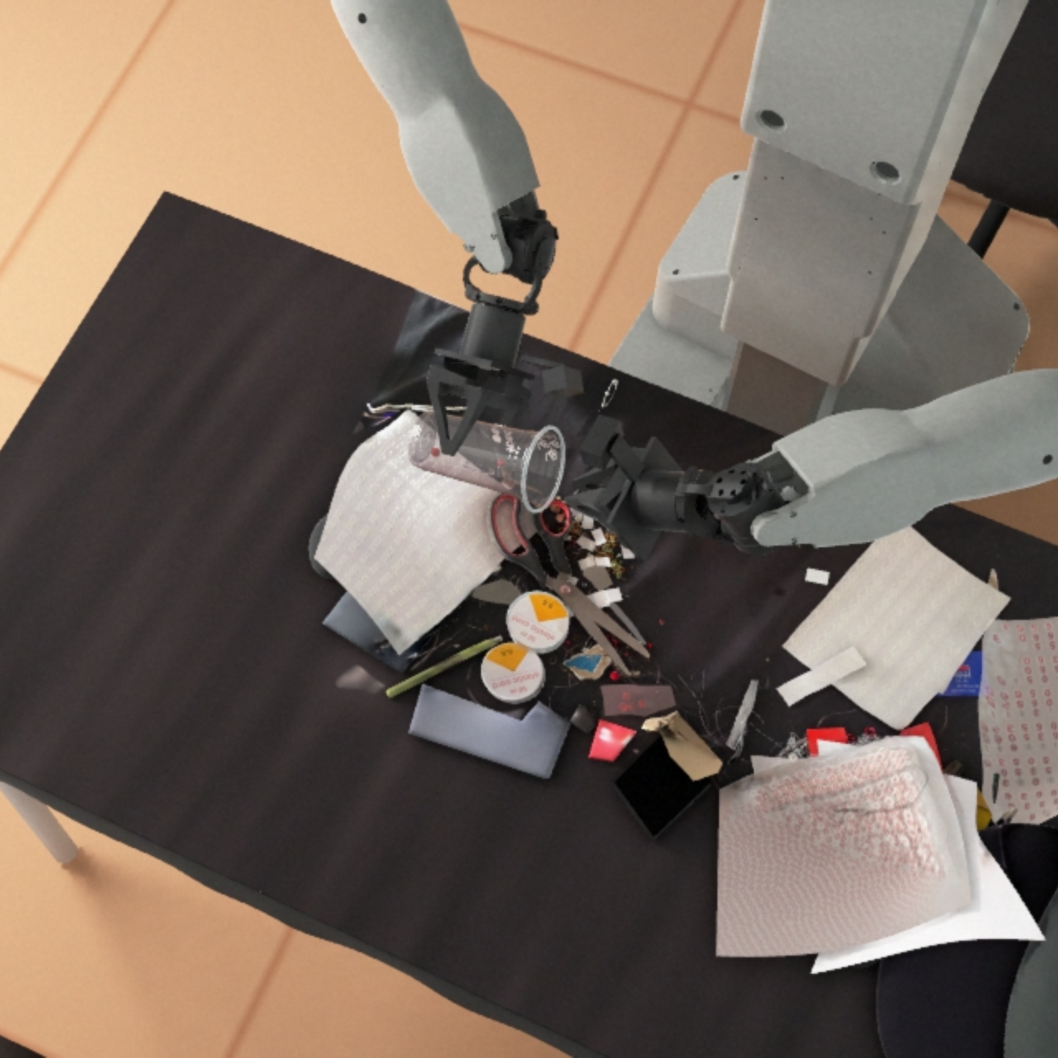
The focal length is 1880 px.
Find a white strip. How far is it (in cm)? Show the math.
Position in the image: (815, 681)
Endpoints: (782, 697), (859, 655)
Size in pixels = √((859 - 782)² + (697 - 655)²) = 88 px
Real size ≈ 9.1 cm
Distance = focal length · real size / size in pixels = 1880 · 9.1 / 88 = 194.4 cm
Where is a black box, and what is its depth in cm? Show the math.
Position in the image: (667, 786)
Endpoints: (625, 804), (697, 735)
Size in pixels = √((697 - 625)² + (804 - 735)²) = 100 px
Real size ≈ 10.3 cm
Distance = focal length · real size / size in pixels = 1880 · 10.3 / 100 = 193.6 cm
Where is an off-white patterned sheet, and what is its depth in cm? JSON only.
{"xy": [433, 544], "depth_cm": 197.9}
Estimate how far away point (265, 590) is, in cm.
198.3
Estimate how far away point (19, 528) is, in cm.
202.1
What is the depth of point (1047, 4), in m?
2.599
